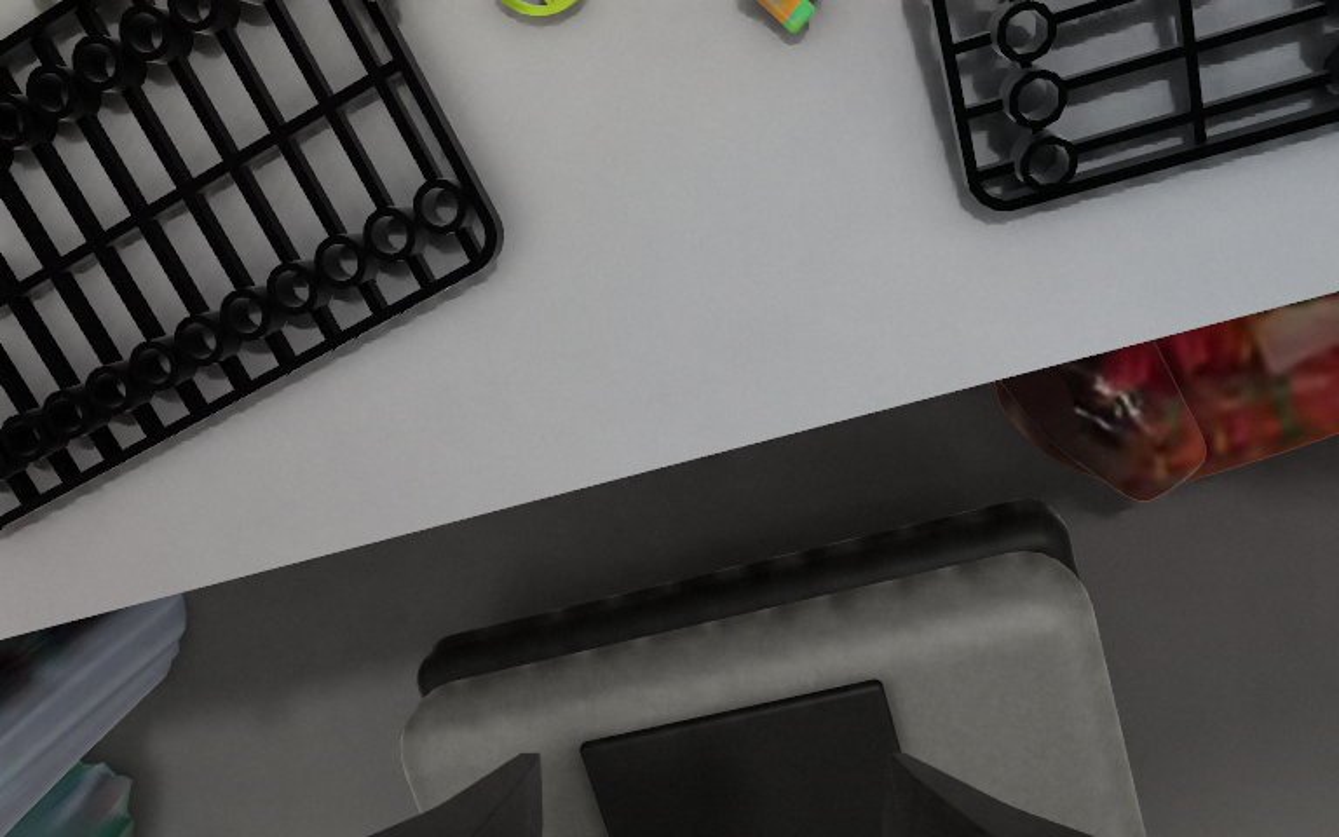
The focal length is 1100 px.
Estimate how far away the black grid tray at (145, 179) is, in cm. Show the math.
True size ≈ 10.6 cm
Opposite edges: (53, 7), (259, 389)
Apparent size = √((259 − 53)² + (389 − 7)²) = 434 px
Distance = focal length × true size ÷ apparent size = 1100 × 10.6 ÷ 434 = 26.9 cm
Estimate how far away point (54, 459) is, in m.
0.304
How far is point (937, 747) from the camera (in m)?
0.689
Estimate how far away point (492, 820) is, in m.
0.120
